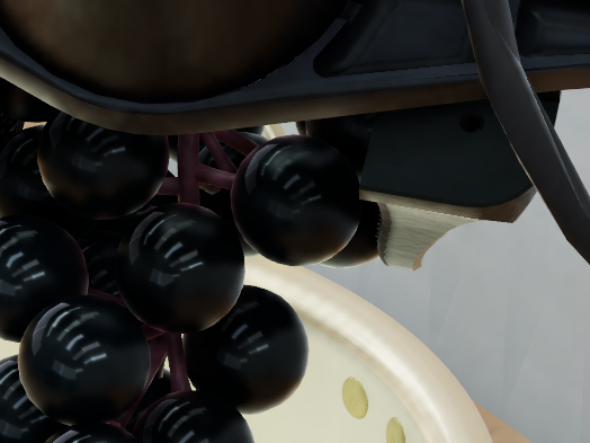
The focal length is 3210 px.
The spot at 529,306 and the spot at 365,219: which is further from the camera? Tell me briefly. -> It would be the spot at 529,306.
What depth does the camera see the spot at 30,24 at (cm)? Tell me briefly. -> Somewhere near 43.9 centimetres.
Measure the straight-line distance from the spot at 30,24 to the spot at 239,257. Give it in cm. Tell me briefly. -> They're about 7.5 centimetres apart.
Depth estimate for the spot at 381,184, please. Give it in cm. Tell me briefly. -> That's 46.0 centimetres.
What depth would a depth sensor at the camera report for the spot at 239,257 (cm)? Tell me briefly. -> Its depth is about 50.1 centimetres.
